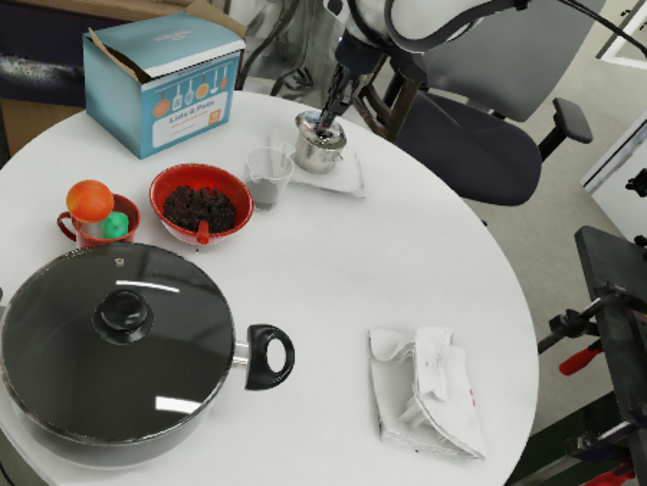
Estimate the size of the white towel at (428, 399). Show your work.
Physical size ≈ 16.1 cm
Edges: (418, 328), (436, 454)
Size in pixels = √((436 − 418)² + (454 − 328)²) = 127 px
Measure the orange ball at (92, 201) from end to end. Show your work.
Physical size ≈ 5.9 cm
Edges: (66, 201), (113, 201)
Size in pixels = 113 − 66 = 47 px
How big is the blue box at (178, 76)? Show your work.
Physical size ≈ 28.7 cm
Edges: (86, 101), (238, 60)
Size in pixels = √((238 − 86)² + (101 − 60)²) = 157 px
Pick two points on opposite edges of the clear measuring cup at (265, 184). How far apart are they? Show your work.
Physical size ≈ 11.0 cm
Edges: (262, 211), (271, 148)
Size in pixels = √((271 − 262)² + (211 − 148)²) = 64 px
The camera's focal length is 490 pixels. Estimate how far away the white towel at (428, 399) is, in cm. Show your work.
Depth = focal length × physical size ÷ size in pixels = 490 × 16.1 ÷ 127 = 62.1 cm
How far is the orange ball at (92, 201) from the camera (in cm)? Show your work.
Depth = focal length × physical size ÷ size in pixels = 490 × 5.9 ÷ 47 = 61.5 cm
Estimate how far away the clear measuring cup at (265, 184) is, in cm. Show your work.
Depth = focal length × physical size ÷ size in pixels = 490 × 11.0 ÷ 64 = 84.2 cm
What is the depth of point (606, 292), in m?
0.730
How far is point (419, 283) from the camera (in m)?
0.829
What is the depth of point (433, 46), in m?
0.630
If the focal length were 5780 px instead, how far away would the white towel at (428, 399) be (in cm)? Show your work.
Depth = focal length × physical size ÷ size in pixels = 5780 × 16.1 ÷ 127 = 732.7 cm
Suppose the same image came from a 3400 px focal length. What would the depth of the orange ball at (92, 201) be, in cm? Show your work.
Depth = focal length × physical size ÷ size in pixels = 3400 × 5.9 ÷ 47 = 426.8 cm
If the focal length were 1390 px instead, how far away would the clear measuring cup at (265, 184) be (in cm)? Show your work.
Depth = focal length × physical size ÷ size in pixels = 1390 × 11.0 ÷ 64 = 238.9 cm
